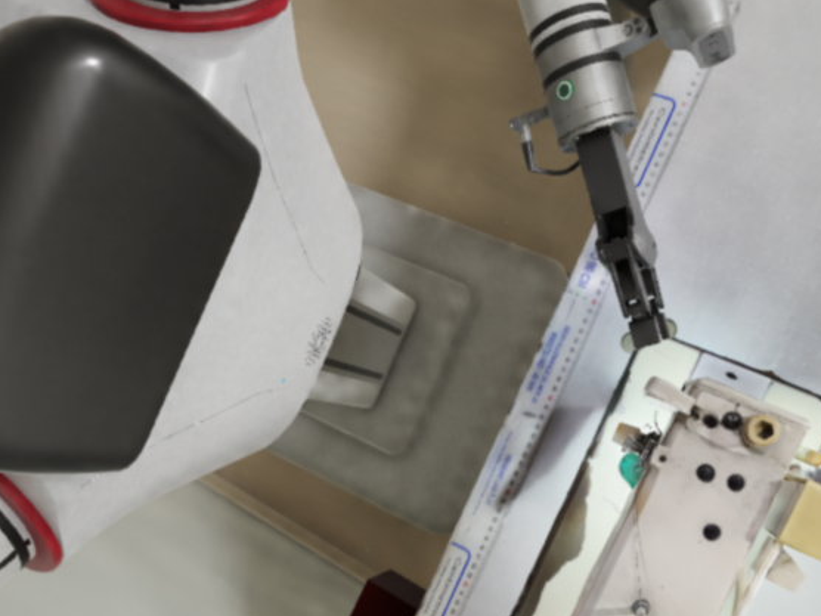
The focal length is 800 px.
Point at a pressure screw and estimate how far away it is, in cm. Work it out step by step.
Position in the image: (753, 427)
Endpoints: (741, 431), (781, 431)
Span in the image = 781 - 741 = 40 px
True span ≈ 2.5 cm
Depth = focal length × true span / span in the image = 800 × 2.5 / 40 = 50.0 cm
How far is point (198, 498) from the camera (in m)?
1.59
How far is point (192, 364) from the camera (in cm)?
44.9
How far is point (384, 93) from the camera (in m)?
1.70
